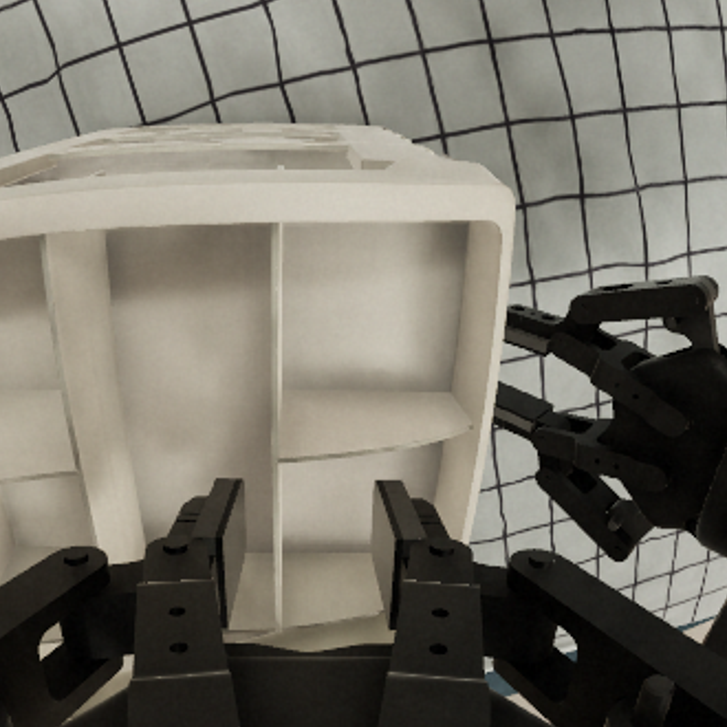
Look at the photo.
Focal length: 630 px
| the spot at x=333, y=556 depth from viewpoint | 0.200 m. |
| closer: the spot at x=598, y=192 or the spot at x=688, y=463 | The spot at x=688, y=463. |
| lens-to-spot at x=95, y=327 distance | 0.145 m. |
